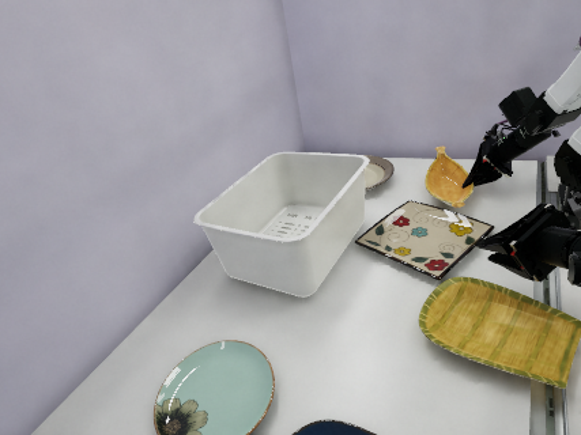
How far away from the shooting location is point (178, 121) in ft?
2.789

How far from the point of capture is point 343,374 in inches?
24.29

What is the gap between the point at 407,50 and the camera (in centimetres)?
107.5

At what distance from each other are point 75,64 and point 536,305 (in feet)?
2.801

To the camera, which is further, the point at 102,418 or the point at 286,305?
the point at 286,305

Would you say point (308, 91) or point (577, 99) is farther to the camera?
point (308, 91)

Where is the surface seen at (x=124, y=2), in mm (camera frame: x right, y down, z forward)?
(-309, -401, 705)

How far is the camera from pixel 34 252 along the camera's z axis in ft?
2.004

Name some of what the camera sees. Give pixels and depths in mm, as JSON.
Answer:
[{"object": "square beige plate", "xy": [438, 242], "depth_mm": 831}, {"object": "orange leaf shaped dish", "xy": [449, 184], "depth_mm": 1018}, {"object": "round mint green plate", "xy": [242, 398], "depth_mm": 605}, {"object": "yellow container", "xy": [498, 343], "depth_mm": 601}, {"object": "white plastic bin", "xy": [252, 222], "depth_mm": 953}]

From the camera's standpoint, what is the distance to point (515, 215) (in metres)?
0.870

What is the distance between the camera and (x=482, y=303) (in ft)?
2.188

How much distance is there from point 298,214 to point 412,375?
0.524 meters

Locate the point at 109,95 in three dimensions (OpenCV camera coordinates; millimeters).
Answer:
(-333, -224, 698)

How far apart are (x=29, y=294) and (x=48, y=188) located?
0.174 meters

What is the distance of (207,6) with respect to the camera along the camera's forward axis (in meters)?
0.891

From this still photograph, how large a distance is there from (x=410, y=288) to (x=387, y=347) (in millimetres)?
146

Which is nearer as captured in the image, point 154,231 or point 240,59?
point 154,231

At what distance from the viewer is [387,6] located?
1.041m
